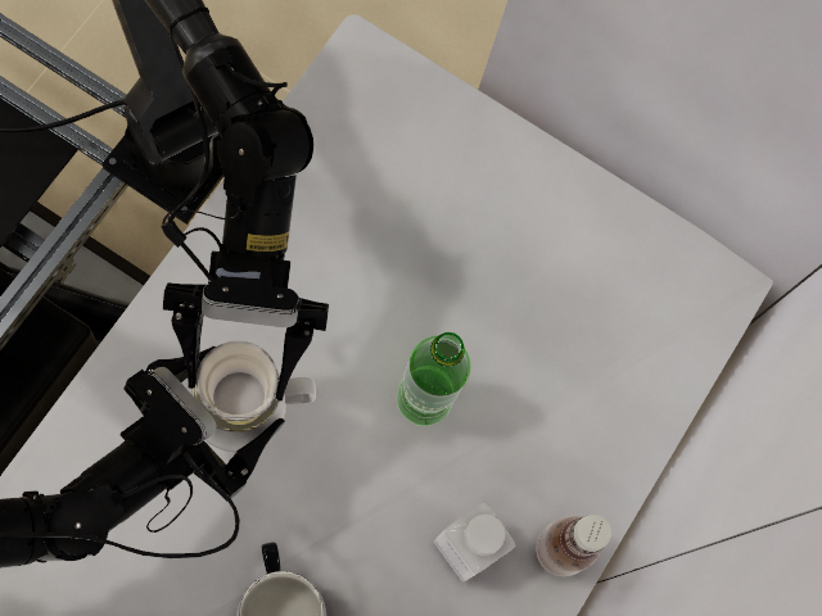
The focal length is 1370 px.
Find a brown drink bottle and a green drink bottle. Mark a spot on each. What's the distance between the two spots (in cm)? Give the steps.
Brown drink bottle: at (573, 542), depth ≈ 134.3 cm
Green drink bottle: at (423, 399), depth ≈ 137.5 cm
Difference across the image ≈ 20.1 cm
Depth difference = 137.5 - 134.3 = 3.2 cm
Distance = √(difference across the image² + depth difference²) = √(20.1² + 3.2²) = 20.4 cm
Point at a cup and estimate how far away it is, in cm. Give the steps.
Position in the image: (236, 367)
Edges: (237, 340), (237, 419)
Size in pixels = 419 - 340 = 79 px
Actual size ≈ 7.3 cm
Depth = focal length · actual size / size in pixels = 1370 · 7.3 / 79 = 126.6 cm
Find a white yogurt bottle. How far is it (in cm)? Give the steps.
Position in the image: (482, 544)
Edges: (458, 519), (490, 564)
Size in pixels = √((490 - 458)² + (564 - 519)²) = 55 px
Actual size ≈ 5.4 cm
Depth = focal length · actual size / size in pixels = 1370 · 5.4 / 55 = 134.5 cm
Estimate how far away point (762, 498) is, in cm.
108.9
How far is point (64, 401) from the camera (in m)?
1.47
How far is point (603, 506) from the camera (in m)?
1.50
